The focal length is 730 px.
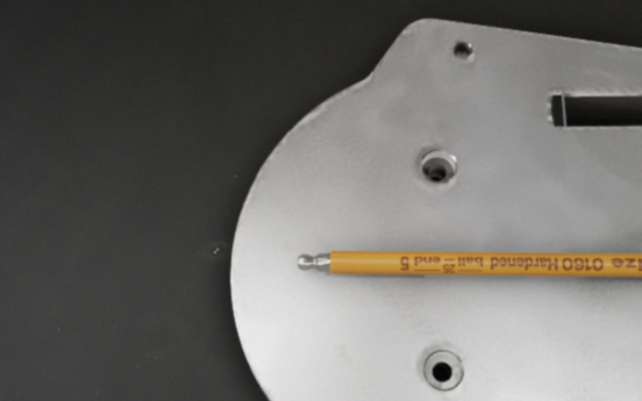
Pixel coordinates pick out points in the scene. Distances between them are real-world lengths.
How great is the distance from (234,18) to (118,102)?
59mm

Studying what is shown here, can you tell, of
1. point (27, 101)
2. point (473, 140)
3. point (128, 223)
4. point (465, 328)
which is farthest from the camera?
point (27, 101)

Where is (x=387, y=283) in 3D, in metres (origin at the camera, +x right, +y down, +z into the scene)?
(0.022, 0.028, 0.244)

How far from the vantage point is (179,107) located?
29.4 cm

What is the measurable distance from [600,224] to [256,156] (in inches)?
5.07

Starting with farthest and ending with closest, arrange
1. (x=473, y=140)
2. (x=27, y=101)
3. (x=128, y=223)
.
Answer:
1. (x=27, y=101)
2. (x=128, y=223)
3. (x=473, y=140)

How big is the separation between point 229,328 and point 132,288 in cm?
4.0

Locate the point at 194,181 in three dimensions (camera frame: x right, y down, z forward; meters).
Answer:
(-0.049, -0.007, 0.284)

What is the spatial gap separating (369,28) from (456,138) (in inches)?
2.72

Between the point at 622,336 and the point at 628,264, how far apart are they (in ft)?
0.076

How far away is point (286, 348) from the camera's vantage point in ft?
0.787

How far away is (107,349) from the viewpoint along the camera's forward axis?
10.48 inches

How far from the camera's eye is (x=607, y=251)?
9.47 inches

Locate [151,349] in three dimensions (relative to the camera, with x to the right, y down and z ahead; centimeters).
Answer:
(-6.1, 5.4, 26.5)

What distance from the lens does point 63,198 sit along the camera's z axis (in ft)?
0.940

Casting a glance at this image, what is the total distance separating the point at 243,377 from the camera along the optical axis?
25.9 centimetres

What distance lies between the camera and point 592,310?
9.26 inches

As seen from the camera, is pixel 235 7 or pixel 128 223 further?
pixel 235 7

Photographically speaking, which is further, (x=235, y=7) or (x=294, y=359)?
(x=235, y=7)

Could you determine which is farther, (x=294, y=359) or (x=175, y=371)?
(x=175, y=371)

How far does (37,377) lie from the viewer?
265 millimetres

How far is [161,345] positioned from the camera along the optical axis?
0.265m

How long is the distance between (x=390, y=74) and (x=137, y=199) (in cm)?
10.8
